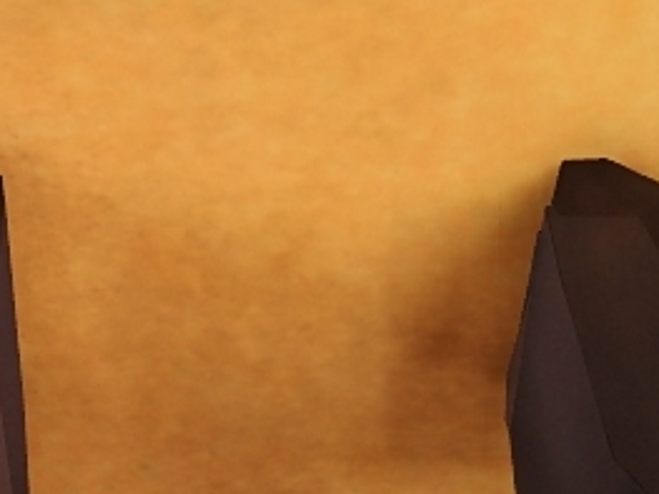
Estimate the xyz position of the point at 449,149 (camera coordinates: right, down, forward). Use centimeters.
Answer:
(0.9, -0.7, 11.2)

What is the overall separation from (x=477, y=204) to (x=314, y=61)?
1.8 centimetres

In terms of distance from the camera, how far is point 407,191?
0.376ft

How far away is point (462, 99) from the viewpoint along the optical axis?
10.9 cm

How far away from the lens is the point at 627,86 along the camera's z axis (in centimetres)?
10.9

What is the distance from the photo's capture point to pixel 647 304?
10.1cm

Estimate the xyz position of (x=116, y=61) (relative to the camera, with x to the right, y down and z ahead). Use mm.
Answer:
(-14, -13, 105)

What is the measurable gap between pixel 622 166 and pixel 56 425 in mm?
52

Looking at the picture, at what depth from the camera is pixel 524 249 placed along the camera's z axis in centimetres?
11.9

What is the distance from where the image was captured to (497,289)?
122 mm

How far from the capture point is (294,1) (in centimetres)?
10.3

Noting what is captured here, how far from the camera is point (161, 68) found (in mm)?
106

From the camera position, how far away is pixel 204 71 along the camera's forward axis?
10.6cm

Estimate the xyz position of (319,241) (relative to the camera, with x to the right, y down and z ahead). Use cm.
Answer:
(-0.1, 0.0, 11.8)

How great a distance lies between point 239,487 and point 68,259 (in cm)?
3.1
